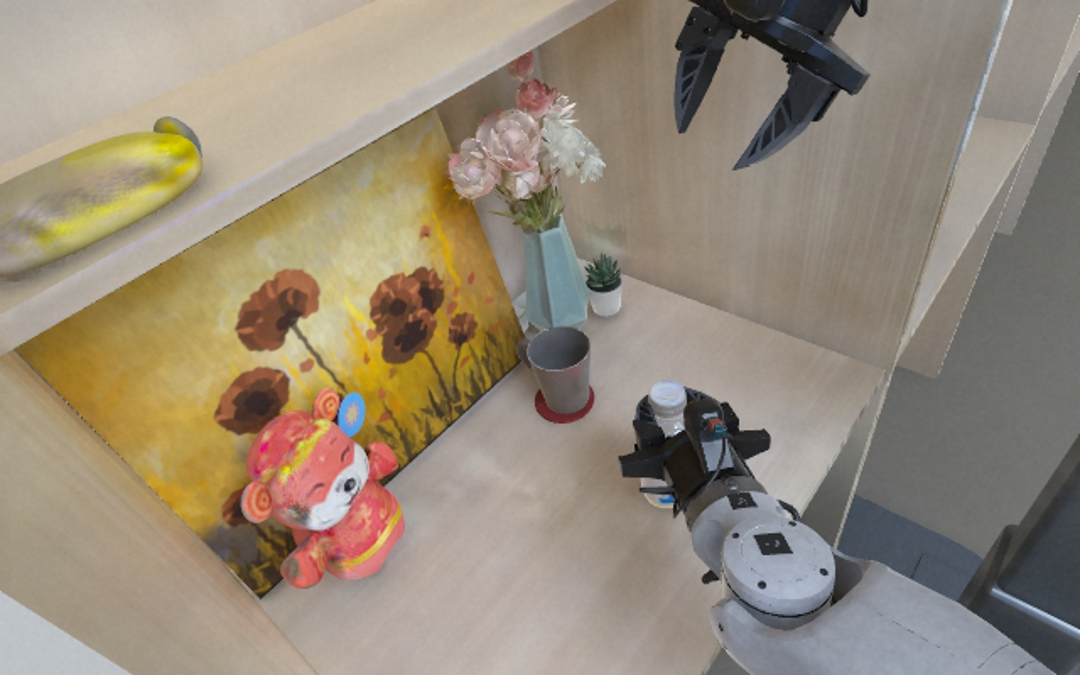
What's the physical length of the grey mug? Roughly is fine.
13 centimetres
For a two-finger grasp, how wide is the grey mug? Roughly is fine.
9 centimetres
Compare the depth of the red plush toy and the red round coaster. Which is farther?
the red round coaster
